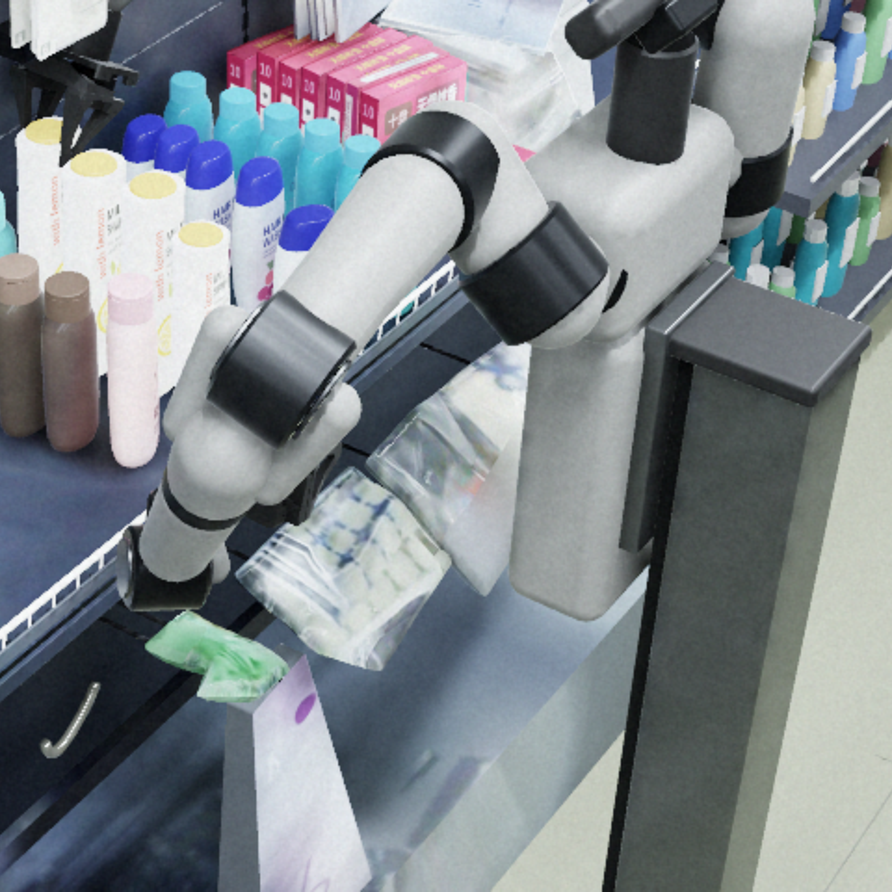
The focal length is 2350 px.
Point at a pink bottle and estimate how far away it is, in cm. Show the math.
Location: (142, 432)
Edges: (107, 391), (157, 390)
Size in the image = √((157 − 107)² + (391 − 390)²) = 50 px
Real size ≈ 4.4 cm
Distance from the camera = focal length × real size / size in the image = 2350 × 4.4 / 50 = 206.8 cm
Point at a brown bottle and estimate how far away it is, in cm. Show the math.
Location: (64, 420)
Edges: (42, 379), (98, 379)
Size in the image = 98 − 42 = 56 px
Real size ≈ 5.1 cm
Distance from the camera = focal length × real size / size in the image = 2350 × 5.1 / 56 = 214.0 cm
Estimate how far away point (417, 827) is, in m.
2.72
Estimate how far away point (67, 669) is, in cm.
262.8
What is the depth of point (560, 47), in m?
2.68
